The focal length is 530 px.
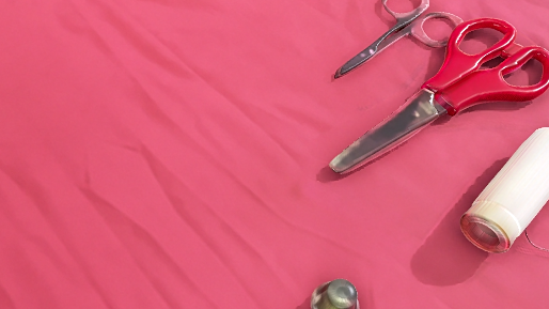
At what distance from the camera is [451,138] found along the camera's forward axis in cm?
27.2

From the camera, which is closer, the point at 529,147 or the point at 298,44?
the point at 529,147

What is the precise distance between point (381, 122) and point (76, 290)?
16.1 centimetres

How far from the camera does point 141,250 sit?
22.5 centimetres

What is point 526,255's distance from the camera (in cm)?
24.2

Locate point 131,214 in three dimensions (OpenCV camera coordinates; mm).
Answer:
(-64, 27, 233)

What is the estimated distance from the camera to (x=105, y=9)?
300 millimetres

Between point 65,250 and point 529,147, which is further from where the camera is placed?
point 529,147

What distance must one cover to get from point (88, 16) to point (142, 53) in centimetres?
4.4

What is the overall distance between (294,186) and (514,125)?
4.67 inches

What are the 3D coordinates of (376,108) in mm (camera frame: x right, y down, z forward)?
(52, -24, 278)

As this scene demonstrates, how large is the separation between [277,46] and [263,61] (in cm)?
1.4

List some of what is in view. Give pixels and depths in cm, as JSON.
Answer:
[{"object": "white thread spool", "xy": [493, 235], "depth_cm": 23.7}, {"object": "thimble", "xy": [328, 299], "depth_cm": 20.5}, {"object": "red handled scissors", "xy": [464, 83], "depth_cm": 28.0}, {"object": "small silver scissors", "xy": [354, 62], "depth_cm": 28.8}]

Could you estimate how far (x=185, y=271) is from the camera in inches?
8.74

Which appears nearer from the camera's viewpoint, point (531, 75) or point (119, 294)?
point (119, 294)

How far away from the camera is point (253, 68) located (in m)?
0.285

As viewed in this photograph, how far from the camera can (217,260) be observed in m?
0.226

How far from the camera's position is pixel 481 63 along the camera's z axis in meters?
0.291
